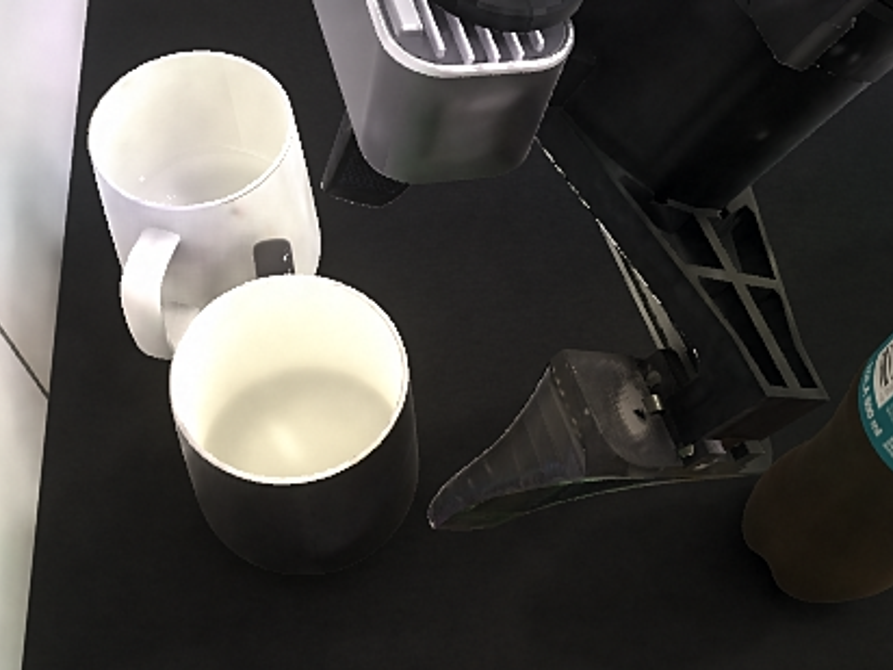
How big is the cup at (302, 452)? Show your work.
Physical size ≈ 13.1 cm
Edge pixels: (260, 241), (327, 572)
Apparent size = √((327 − 260)² + (572 − 241)²) = 338 px
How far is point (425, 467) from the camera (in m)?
0.41
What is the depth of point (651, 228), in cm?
16.9
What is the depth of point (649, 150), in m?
0.17
